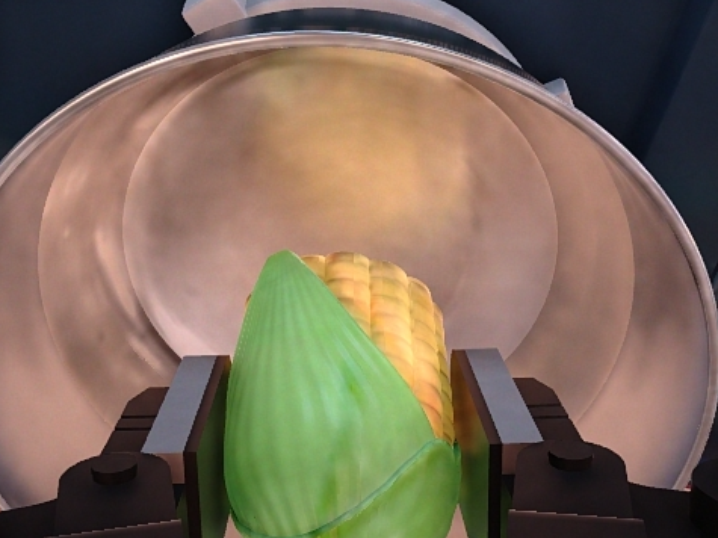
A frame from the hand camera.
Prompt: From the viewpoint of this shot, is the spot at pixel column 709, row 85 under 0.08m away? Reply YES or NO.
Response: NO

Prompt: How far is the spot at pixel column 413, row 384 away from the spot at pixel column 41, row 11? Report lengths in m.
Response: 0.096m

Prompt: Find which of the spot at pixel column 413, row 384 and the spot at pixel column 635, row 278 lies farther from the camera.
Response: The spot at pixel column 635, row 278

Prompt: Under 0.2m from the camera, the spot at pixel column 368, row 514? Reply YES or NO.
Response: YES

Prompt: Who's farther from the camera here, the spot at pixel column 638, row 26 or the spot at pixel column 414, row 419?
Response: The spot at pixel column 638, row 26

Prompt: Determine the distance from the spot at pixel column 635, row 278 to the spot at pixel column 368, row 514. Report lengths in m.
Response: 0.070m

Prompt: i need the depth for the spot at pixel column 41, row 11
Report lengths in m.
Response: 0.179m

